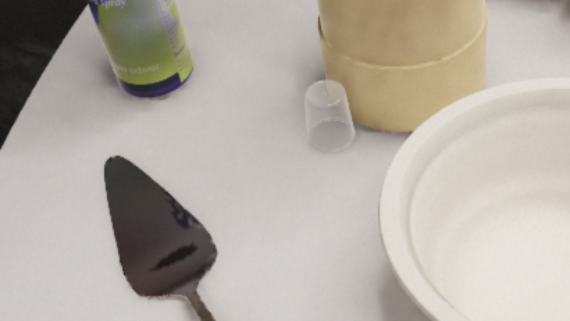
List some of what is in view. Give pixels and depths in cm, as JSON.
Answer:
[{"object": "metal utensil", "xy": [166, 264], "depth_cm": 42.0}, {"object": "white bowl", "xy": [544, 178], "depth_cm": 40.8}]

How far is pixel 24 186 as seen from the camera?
0.478 metres

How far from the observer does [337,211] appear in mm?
430

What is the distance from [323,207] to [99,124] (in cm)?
16.1

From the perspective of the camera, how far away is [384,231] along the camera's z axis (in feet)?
1.119

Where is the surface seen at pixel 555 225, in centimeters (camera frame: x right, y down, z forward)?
(13.2, 3.2, 40.2)

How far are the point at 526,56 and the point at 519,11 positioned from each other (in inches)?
1.73

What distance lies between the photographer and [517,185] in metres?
0.409

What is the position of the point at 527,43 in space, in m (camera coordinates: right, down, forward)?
(0.149, -0.072, 0.498)

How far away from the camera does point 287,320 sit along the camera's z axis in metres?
0.390

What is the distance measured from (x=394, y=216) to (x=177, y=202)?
0.147 metres

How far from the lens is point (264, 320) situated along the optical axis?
15.43 inches

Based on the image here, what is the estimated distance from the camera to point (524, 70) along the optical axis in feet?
1.583

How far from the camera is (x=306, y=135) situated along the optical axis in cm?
47.2
